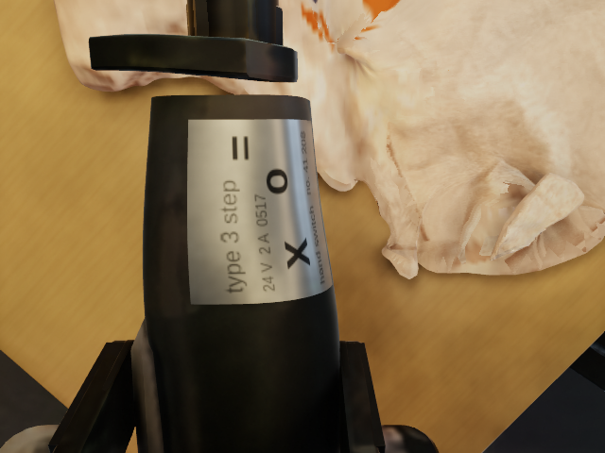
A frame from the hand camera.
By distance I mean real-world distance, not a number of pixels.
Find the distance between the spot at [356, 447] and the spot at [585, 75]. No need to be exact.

~10 inches

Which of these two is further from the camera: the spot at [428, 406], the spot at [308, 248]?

the spot at [428, 406]

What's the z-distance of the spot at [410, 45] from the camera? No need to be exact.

~10 inches

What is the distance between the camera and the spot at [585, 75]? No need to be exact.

~11 inches

